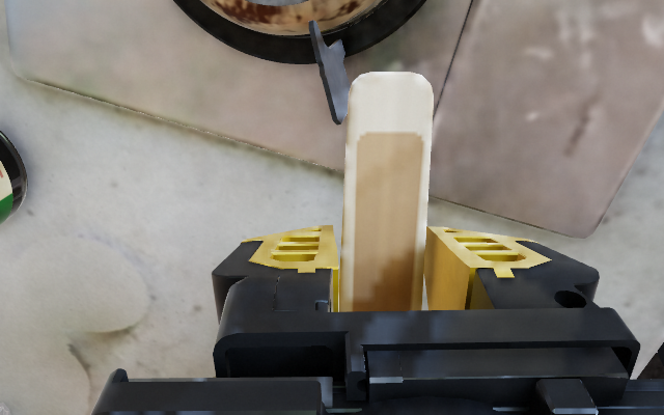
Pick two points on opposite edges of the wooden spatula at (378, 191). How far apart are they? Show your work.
Actual size ~ 2.4 cm
Endpoints: (343, 190), (428, 194)
Apparent size = sqrt((428 - 343)**2 + (194 - 190)**2) = 85 px
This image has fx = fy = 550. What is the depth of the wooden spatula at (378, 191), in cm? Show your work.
Depth = focal length * actual size / apparent size = 550 * 2.4 / 85 = 15.5 cm
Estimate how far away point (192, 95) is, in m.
0.362
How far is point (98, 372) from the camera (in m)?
0.541
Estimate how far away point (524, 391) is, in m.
0.085
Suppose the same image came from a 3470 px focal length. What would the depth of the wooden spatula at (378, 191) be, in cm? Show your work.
Depth = focal length * actual size / apparent size = 3470 * 2.4 / 85 = 98.0 cm
